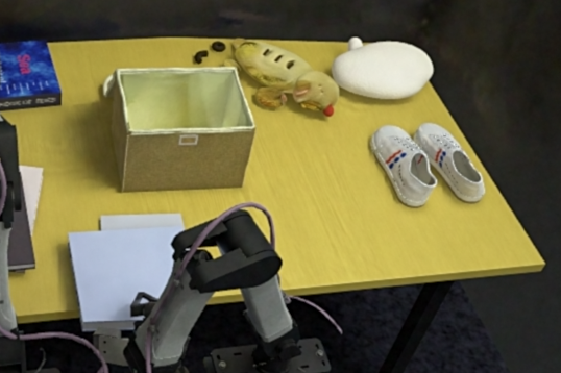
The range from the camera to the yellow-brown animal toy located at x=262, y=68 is two hundred three centimetres.
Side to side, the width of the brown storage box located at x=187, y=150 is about thirty-one centimetres.
